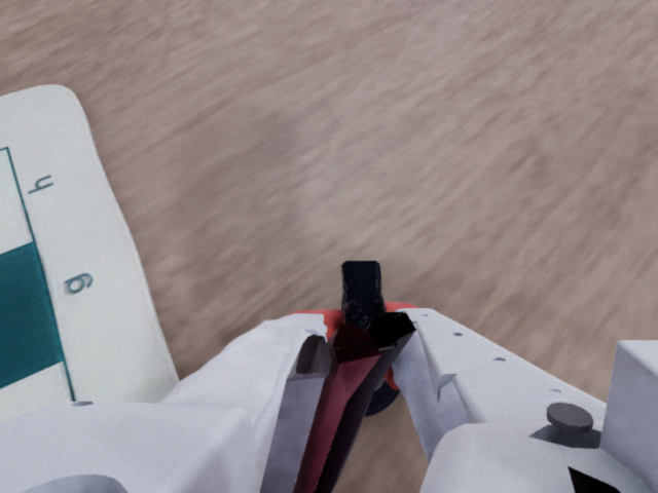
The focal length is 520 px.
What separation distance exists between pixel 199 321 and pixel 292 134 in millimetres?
68

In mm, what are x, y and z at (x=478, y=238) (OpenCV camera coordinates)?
(43, -2, 148)

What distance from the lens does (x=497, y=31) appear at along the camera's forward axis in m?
0.19

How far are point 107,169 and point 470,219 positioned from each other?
0.11 metres

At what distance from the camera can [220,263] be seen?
0.477 feet

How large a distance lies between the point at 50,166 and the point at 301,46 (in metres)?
0.09

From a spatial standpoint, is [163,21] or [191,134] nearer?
[191,134]

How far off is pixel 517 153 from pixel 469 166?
17mm

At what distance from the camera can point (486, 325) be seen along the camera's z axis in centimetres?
13.5

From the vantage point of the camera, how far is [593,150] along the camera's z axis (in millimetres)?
163

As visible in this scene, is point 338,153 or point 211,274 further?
point 338,153

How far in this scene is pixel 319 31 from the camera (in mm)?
192

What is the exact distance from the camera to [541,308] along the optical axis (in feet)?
0.45

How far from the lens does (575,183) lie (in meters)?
0.16

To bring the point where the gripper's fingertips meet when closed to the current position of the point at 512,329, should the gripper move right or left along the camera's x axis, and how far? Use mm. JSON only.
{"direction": "right", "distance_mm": 51}

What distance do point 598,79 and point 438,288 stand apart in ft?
0.33

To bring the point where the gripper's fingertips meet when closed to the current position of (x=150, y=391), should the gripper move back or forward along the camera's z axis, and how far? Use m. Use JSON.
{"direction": "forward", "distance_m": 0.019}

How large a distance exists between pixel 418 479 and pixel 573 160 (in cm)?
10.6

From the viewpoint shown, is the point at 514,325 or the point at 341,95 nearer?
the point at 514,325

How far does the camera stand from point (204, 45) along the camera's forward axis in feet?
0.62

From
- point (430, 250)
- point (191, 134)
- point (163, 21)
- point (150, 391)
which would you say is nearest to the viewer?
point (150, 391)

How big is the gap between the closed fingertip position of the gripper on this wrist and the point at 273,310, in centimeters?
3.4

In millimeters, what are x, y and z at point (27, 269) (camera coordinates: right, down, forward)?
(-82, 6, 142)

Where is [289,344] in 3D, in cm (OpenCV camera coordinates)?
(-0.6, 1.5, 7.8)

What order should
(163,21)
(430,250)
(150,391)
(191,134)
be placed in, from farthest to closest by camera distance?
(163,21) > (191,134) > (430,250) > (150,391)

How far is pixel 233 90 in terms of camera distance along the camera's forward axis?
0.18 m

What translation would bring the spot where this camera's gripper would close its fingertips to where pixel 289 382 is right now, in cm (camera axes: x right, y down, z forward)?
(0.2, -1.0, -8.8)
